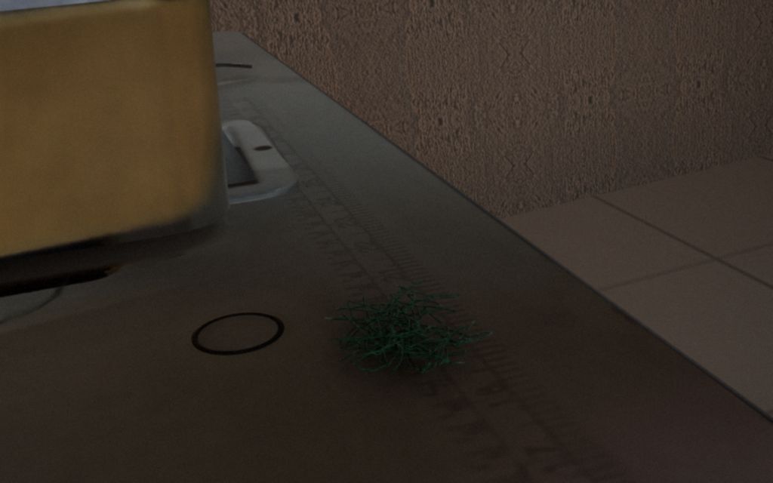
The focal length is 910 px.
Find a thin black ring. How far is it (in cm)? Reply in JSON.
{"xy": [238, 335], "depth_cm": 23.7}
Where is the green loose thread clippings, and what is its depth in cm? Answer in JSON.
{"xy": [404, 339], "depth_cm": 21.0}
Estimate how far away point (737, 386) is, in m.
1.45
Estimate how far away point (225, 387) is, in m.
0.21
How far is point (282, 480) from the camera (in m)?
0.18
